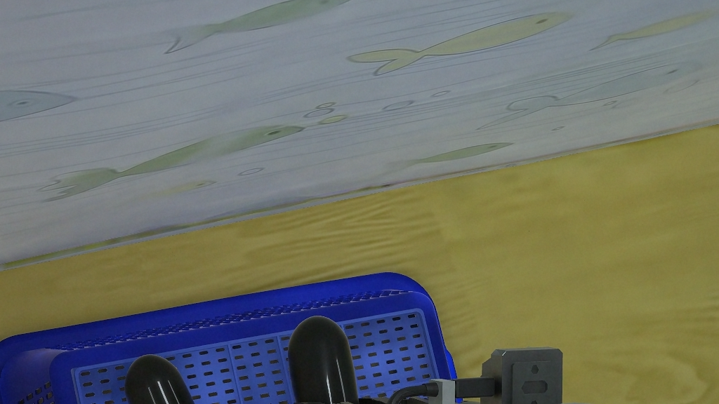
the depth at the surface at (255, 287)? 6 feet
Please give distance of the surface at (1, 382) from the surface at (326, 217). 1 foot
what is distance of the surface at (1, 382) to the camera 5 feet
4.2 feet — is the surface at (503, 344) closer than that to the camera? No
